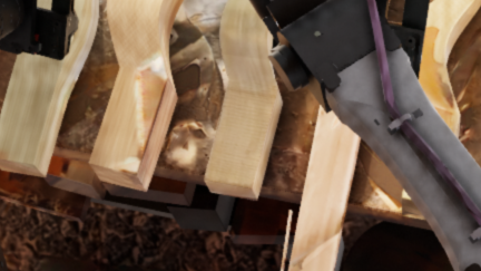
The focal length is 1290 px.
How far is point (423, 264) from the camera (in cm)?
166.6
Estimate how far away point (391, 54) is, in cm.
92.8
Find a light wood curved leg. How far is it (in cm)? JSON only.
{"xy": [242, 32], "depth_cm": 140.9}
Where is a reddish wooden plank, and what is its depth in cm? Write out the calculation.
Pixel: (333, 161)
Edge pixels: (299, 211), (343, 220)
Size in the image = √((343 − 299)² + (220 − 211)²) = 45 px
Actual size ≈ 4.8 cm
Distance = focal length × actual size ÷ size in the image = 1290 × 4.8 ÷ 45 = 137.6 cm
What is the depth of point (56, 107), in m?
1.450
